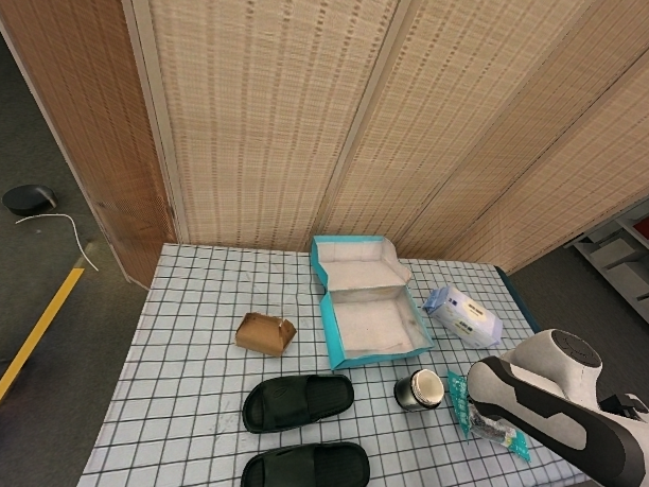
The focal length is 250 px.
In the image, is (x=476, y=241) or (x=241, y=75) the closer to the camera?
(x=241, y=75)

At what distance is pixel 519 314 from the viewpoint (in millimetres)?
1011

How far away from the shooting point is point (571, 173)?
110.9 centimetres

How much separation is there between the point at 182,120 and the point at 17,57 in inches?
20.10

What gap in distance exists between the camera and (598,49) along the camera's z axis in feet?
2.34

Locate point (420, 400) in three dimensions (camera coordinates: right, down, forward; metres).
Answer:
(0.231, 0.380, 0.604)

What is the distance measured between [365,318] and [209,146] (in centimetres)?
66.0

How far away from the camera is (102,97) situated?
1.842 feet

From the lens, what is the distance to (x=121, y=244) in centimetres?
110.2

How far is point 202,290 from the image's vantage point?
0.72 meters

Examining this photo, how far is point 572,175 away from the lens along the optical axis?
43.91 inches

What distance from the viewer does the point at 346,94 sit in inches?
23.51

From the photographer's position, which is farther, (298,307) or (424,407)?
(298,307)

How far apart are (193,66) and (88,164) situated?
61.6 centimetres

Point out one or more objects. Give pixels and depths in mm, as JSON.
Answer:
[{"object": "brown cardboard box", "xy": [262, 329], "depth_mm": 609}, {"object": "light blue shoe box", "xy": [387, 305], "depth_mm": 859}, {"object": "black sandal", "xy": [287, 402], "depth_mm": 555}, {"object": "dark cylindrical container", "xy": [408, 400], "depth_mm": 631}]

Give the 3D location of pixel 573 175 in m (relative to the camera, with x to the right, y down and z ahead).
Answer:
(1.107, -0.303, 1.114)

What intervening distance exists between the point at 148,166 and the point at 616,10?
4.106 feet

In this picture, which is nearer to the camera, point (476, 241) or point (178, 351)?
point (178, 351)
